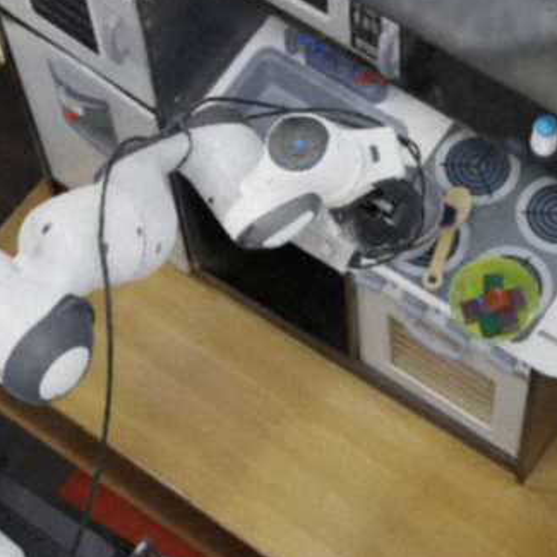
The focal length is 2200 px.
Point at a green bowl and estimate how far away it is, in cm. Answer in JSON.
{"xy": [518, 276], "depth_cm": 292.4}
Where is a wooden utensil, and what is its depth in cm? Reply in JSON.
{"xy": [463, 203], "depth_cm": 298.6}
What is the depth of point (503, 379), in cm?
306.5
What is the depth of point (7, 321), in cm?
225.1
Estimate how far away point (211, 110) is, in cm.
257.2
